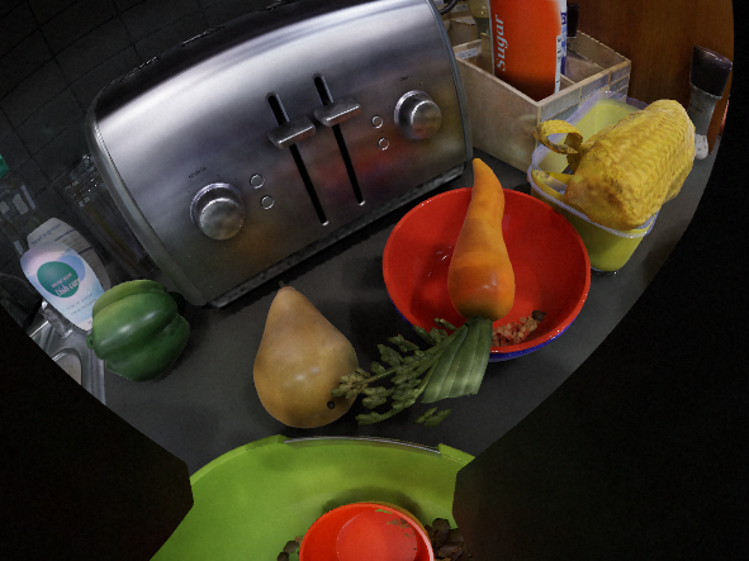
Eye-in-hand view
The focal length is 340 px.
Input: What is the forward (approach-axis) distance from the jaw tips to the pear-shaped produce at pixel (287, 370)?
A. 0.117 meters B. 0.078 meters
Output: A. 0.117 meters
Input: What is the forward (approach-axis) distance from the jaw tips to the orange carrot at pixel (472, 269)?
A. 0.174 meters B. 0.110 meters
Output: B. 0.110 meters
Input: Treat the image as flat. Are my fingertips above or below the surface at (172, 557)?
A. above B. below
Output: A. above
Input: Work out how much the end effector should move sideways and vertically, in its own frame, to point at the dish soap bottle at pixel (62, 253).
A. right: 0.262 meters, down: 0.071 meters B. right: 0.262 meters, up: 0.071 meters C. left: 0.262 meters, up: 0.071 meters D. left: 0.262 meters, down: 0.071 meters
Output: C. left: 0.262 meters, up: 0.071 meters
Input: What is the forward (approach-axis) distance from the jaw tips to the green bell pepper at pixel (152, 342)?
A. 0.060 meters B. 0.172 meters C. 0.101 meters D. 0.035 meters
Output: B. 0.172 meters
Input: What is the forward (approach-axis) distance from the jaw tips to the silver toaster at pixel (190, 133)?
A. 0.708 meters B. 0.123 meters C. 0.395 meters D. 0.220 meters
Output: B. 0.123 meters
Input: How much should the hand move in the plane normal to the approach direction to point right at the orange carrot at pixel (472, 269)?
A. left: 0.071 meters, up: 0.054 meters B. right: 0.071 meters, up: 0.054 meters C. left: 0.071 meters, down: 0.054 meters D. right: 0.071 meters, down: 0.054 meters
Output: B. right: 0.071 meters, up: 0.054 meters
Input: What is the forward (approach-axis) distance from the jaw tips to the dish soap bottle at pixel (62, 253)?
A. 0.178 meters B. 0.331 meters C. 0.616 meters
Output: A. 0.178 meters
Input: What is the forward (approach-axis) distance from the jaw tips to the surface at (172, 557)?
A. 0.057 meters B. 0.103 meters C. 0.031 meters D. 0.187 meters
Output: A. 0.057 meters
